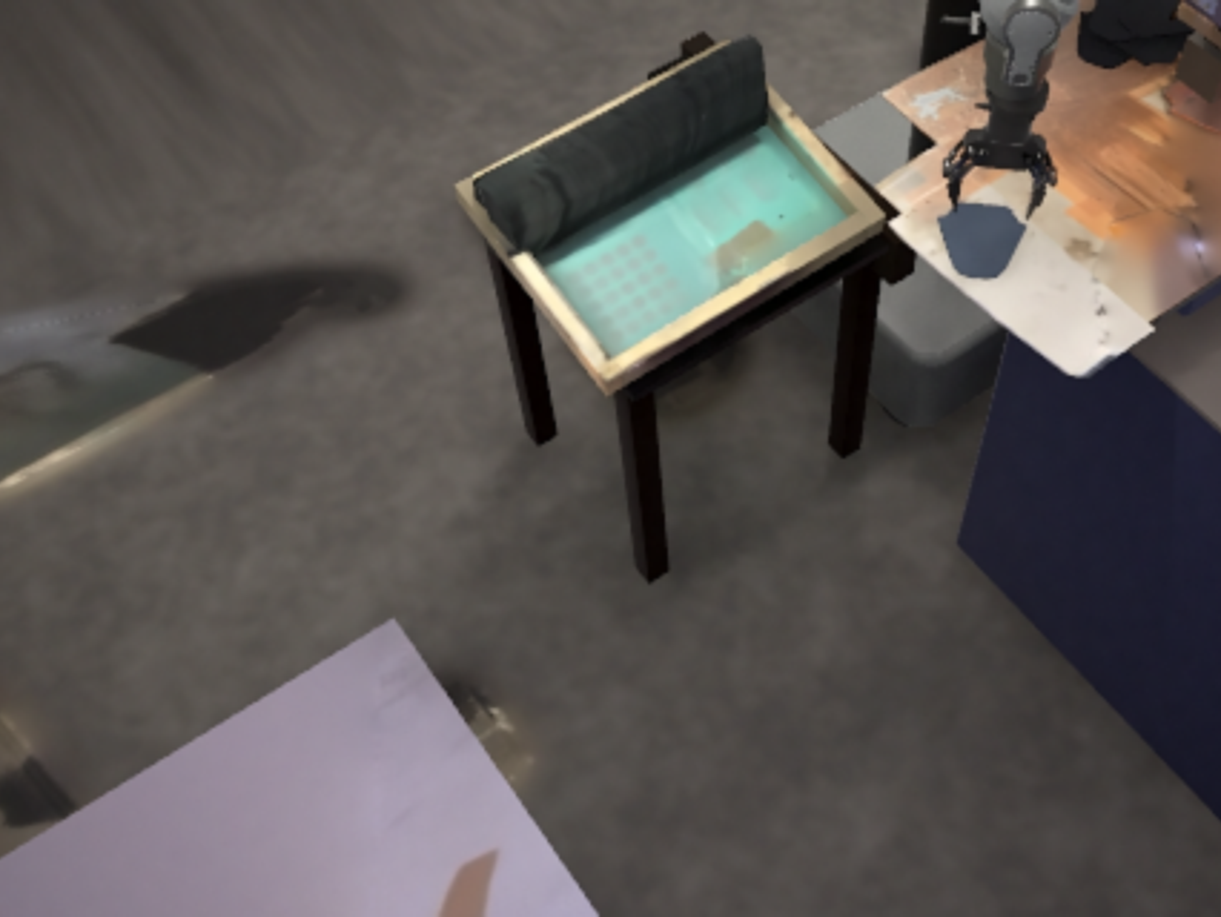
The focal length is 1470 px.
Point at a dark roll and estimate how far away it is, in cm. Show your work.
Location: (503, 193)
Edges: (499, 163), (546, 248)
Size in the image = sqrt((546 - 499)**2 + (248 - 163)**2) = 97 px
Real size ~ 13.6 cm
Depth = focal length * real size / size in the image = 1470 * 13.6 / 97 = 206.1 cm
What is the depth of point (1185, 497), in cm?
196.9
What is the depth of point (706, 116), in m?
2.148
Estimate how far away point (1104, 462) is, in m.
2.090
